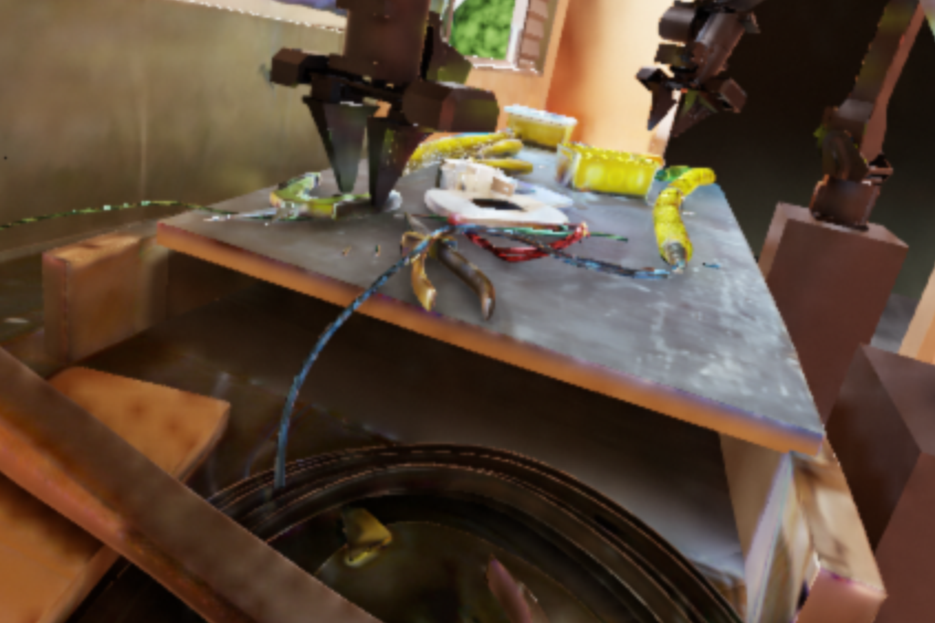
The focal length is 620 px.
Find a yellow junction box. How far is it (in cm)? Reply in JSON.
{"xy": [580, 166], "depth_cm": 71.7}
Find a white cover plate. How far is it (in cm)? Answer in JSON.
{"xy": [452, 202], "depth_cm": 52.3}
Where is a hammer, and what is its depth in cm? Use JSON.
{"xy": [71, 458], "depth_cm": 24.1}
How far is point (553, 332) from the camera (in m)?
0.337
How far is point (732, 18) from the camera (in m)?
0.960
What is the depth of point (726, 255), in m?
0.567
